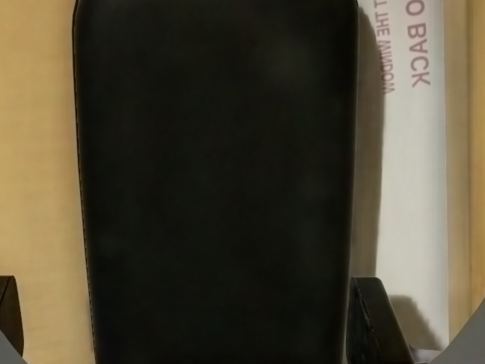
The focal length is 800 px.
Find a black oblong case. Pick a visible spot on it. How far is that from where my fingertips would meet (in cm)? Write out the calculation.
Where the fingertips would meet: pixel (184, 289), depth ≈ 19.7 cm
Black oblong case: pixel (268, 70), depth ≈ 17.2 cm
Ahead = object depth - fingertip depth = 17.2 - 19.7 = -2.5 cm
Right of the fingertips ≈ 1.9 cm
Down from the fingertips ≈ -5.1 cm
Distance = √(ahead² + right² + down²) = √((-2.5)² + 1.9² + (-5.1)²) = 6.0 cm
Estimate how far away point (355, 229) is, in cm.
22.6
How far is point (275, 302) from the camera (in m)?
0.191
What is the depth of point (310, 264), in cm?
18.9
